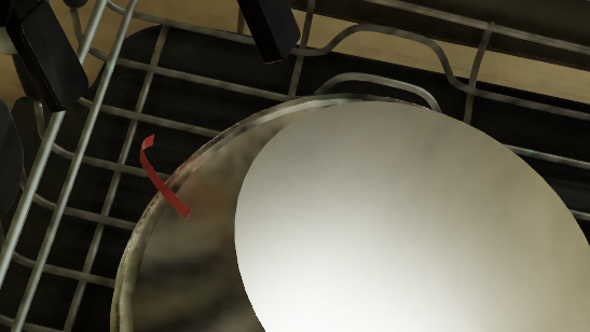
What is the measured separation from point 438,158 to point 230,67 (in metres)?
0.16

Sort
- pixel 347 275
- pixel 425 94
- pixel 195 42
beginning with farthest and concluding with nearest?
pixel 195 42, pixel 425 94, pixel 347 275

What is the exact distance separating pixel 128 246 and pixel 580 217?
225 millimetres

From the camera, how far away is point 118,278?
51.8 centimetres

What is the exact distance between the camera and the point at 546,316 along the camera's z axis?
0.50 metres

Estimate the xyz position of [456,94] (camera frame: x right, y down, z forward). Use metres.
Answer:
(0.086, -0.038, 0.652)

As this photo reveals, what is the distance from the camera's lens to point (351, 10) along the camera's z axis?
0.64 m

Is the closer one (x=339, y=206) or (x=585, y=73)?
(x=339, y=206)

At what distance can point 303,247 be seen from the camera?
482 mm

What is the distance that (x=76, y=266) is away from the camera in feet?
1.92

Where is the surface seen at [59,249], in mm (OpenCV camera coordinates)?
(-113, 40, 591)

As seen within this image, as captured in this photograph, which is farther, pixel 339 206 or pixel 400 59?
pixel 400 59

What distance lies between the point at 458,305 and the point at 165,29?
238 mm

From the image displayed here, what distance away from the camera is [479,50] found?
0.63 metres

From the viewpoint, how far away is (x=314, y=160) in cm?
50.9

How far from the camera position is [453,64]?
0.71 metres

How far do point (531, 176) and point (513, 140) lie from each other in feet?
0.32

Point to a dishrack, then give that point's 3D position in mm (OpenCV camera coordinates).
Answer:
(433, 4), at (70, -82, 626)
